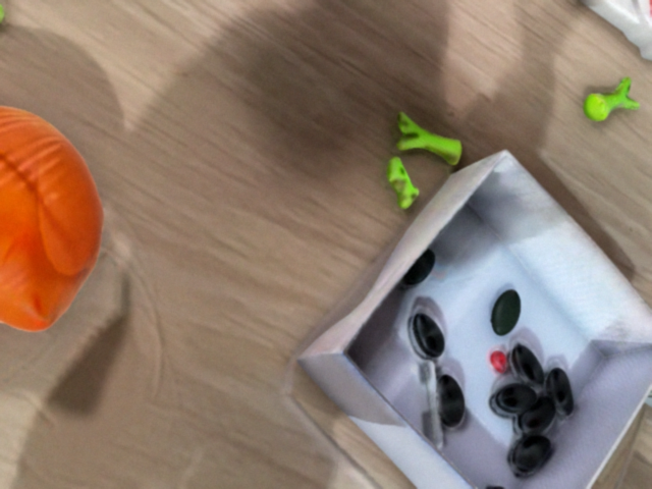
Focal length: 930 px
Which one is more in the foreground, the black eye at (555, 380) or pixel (460, 479)? Tell me briefly.
The closer one is pixel (460, 479).
Which is nearest the camera out of the green scrap at (599, 103) and pixel (182, 335)? Tell me briefly.
Pixel (182, 335) is closest.
Tell me if pixel (472, 181) is nearer to the camera than 5 in. (Y/N)
N
What's farther from the viewpoint: pixel (82, 126) or pixel (580, 109)? Tell me briefly.
Pixel (580, 109) lies farther out.
I'd like the distance from the camera to pixel (132, 65). Answer in inches. Tell me briefly.
Around 9.0 in.
Work out how far pixel (10, 354) is from the camera's viewpoint. Answer in inches. Tell me briefly.
I'd say 8.2 in.
Any idea how far pixel (460, 479) is from pixel (10, 354)? Answer in inches. Tell me briefly.
My estimate is 4.2 in.
